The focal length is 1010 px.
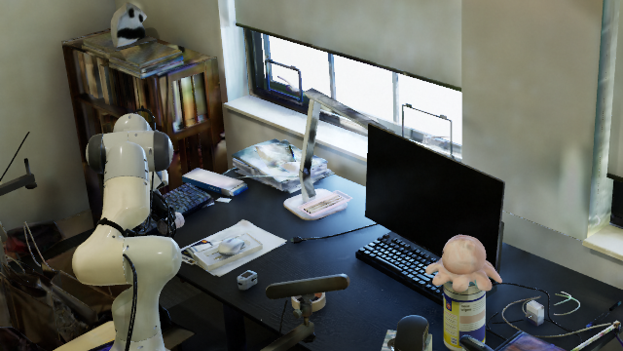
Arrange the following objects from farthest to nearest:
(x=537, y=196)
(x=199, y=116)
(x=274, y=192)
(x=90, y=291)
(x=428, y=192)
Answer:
(x=199, y=116)
(x=90, y=291)
(x=274, y=192)
(x=537, y=196)
(x=428, y=192)

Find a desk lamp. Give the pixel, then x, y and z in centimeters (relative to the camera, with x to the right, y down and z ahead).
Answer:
(344, 109), at (10.3, -20.8, 319.2)

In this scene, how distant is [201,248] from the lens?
3.186 m

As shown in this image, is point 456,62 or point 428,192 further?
point 456,62

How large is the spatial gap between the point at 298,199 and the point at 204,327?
0.926 metres

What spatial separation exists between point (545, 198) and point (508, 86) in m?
0.363

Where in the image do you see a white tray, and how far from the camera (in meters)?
(209, 253), 3.145 meters

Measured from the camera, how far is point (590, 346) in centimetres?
261.7

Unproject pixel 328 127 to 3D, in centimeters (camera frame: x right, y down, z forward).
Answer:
(6.6, -18.8, 392.7)

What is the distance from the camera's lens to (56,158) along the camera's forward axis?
4719 mm

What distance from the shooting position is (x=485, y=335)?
2687mm

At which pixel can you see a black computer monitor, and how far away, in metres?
[437,209], 2.852 metres

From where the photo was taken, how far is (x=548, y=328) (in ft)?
8.867

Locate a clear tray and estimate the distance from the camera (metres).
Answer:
[322,199], 3.433 metres

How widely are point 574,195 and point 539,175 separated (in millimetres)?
130

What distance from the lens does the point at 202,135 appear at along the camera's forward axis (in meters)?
4.356

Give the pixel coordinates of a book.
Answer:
(149, 53)

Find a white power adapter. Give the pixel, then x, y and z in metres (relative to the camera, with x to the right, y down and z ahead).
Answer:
(531,309), at (0.592, 0.359, 2.706)

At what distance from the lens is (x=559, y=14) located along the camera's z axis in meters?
2.836

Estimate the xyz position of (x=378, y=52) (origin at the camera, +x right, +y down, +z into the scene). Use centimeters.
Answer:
(23.4, -43.3, 354.2)

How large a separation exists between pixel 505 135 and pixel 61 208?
247.6 cm

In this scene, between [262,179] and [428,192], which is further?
[262,179]

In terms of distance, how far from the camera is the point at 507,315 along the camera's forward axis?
276.8cm
